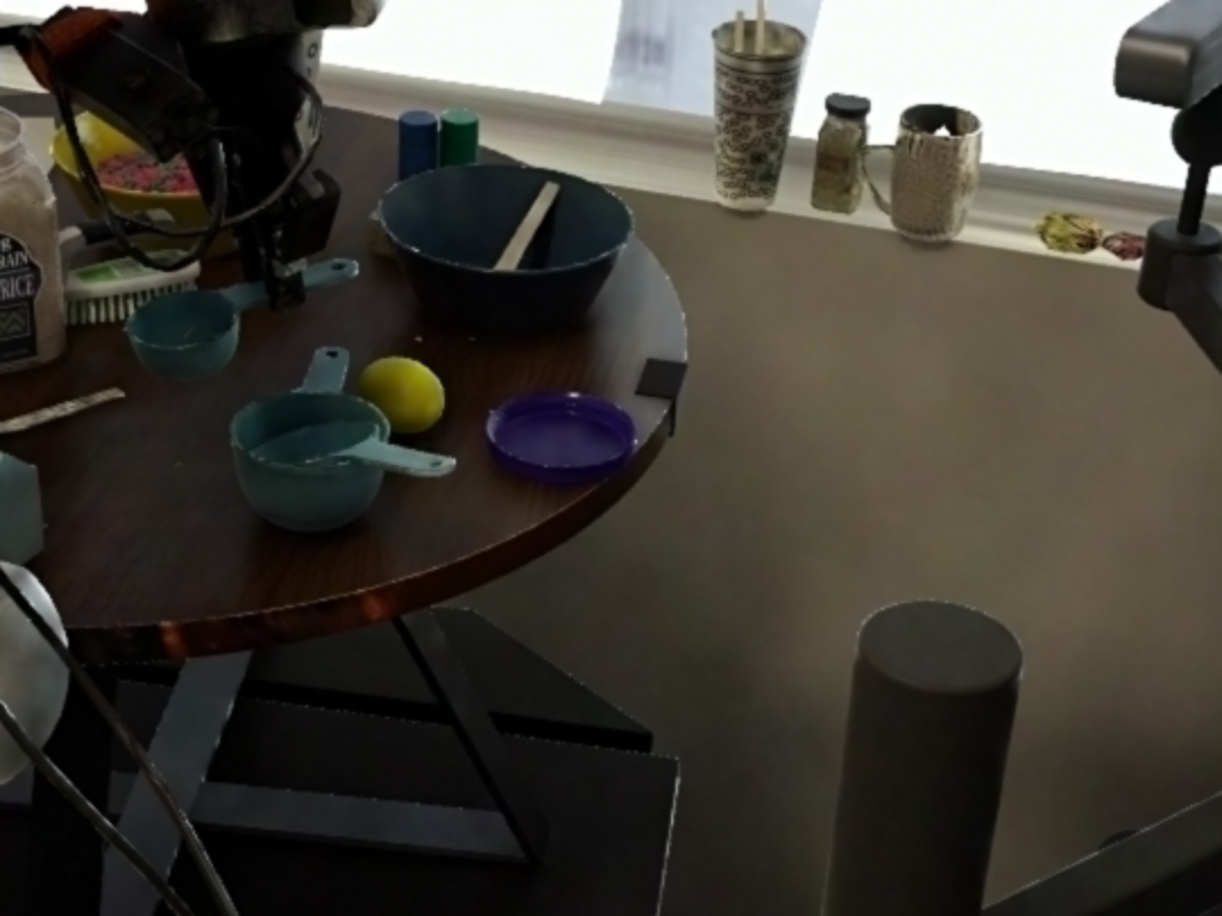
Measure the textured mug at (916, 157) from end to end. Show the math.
True size ≈ 12.4 cm
Edges: (908, 235), (922, 104)
Size in the image = √((922 - 908)² + (235 - 104)²) = 132 px
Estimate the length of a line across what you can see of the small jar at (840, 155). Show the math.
True size ≈ 11.2 cm
Edges: (833, 212), (849, 95)
Size in the image = √((849 - 833)² + (212 - 95)²) = 118 px
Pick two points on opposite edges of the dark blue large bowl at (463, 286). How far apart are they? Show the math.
True size ≈ 15.3 cm
Edges: (392, 250), (622, 250)
Size in the image = 622 - 392 = 230 px
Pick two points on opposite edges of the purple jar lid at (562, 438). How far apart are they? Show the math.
True size ≈ 9.4 cm
Edges: (487, 438), (636, 438)
Size in the image = 636 - 487 = 149 px
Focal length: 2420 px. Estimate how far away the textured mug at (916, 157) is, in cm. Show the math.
Depth = focal length · true size / size in the image = 2420 · 12.4 / 132 = 227.3 cm
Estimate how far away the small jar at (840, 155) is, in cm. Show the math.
Depth = focal length · true size / size in the image = 2420 · 11.2 / 118 = 229.7 cm
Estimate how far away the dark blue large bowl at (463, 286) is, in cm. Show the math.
Depth = focal length · true size / size in the image = 2420 · 15.3 / 230 = 161.0 cm
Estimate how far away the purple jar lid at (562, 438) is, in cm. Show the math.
Depth = focal length · true size / size in the image = 2420 · 9.4 / 149 = 152.7 cm
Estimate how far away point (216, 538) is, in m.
1.397
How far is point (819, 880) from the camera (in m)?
2.726
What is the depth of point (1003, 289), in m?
2.309
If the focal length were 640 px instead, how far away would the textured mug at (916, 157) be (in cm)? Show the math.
Depth = focal length · true size / size in the image = 640 · 12.4 / 132 = 60.1 cm
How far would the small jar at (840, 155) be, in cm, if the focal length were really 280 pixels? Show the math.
Depth = focal length · true size / size in the image = 280 · 11.2 / 118 = 26.6 cm
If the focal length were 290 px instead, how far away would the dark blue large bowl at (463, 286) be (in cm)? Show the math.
Depth = focal length · true size / size in the image = 290 · 15.3 / 230 = 19.3 cm
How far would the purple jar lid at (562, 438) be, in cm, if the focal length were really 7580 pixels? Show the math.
Depth = focal length · true size / size in the image = 7580 · 9.4 / 149 = 478.2 cm
